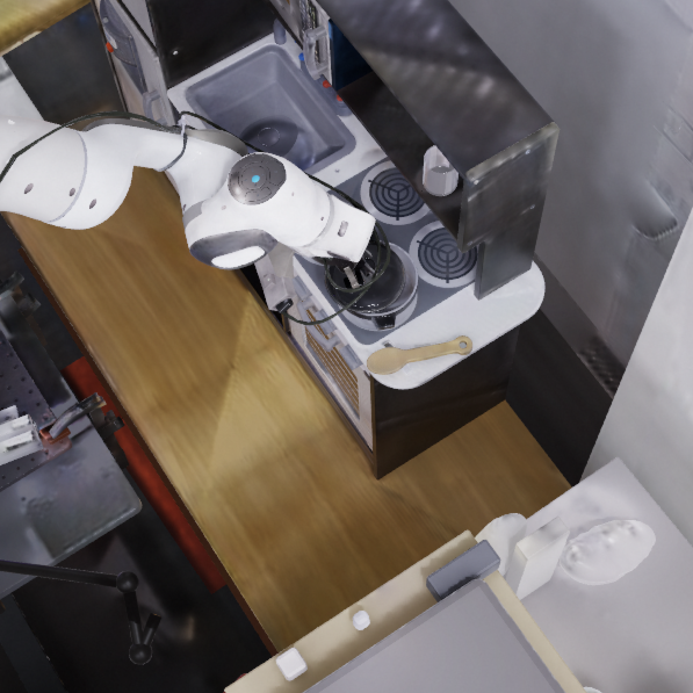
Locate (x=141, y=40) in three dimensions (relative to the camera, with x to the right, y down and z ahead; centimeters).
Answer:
(-32.9, -49.0, 216.9)

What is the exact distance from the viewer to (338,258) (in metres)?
1.759

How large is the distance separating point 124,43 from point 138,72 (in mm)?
76

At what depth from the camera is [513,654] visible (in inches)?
50.12

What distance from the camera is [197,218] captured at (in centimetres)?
169.4

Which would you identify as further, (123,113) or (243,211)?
(243,211)

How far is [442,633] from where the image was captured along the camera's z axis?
128.3 centimetres

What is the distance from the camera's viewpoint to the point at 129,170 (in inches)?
61.66

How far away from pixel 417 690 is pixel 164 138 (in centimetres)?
76.2

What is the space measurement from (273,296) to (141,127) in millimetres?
293

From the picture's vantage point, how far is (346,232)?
1.736m

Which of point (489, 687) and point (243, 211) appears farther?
point (243, 211)

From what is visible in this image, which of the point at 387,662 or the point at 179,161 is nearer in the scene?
the point at 387,662

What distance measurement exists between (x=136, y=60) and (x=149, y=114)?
9.0 centimetres

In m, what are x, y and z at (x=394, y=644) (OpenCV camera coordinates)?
(0.045, 0.283, 1.280)

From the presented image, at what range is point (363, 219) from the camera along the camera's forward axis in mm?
1737

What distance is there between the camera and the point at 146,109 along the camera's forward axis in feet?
7.468

